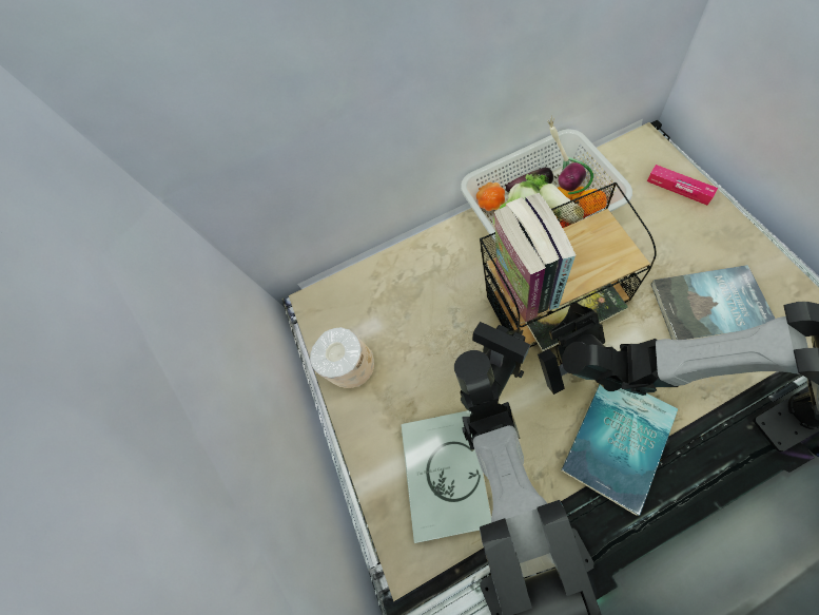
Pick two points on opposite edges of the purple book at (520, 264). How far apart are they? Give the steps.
Physical size ~ 18.1 cm
Opposite edges: (494, 211), (539, 304)
Apparent size = sqrt((539 - 494)**2 + (304 - 211)**2) = 103 px
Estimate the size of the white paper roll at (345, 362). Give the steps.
Physical size ~ 13.9 cm
Opposite edges: (320, 337), (364, 381)
Apparent size = sqrt((364 - 320)**2 + (381 - 337)**2) = 62 px
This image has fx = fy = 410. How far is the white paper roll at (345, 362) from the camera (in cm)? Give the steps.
Distance = focal length * physical size / apparent size = 410 * 13.9 / 62 = 91.9 cm
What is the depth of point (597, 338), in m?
0.820
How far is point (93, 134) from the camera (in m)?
0.590
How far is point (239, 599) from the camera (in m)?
0.454
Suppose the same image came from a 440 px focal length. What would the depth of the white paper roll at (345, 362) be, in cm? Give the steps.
Distance = focal length * physical size / apparent size = 440 * 13.9 / 62 = 98.6 cm
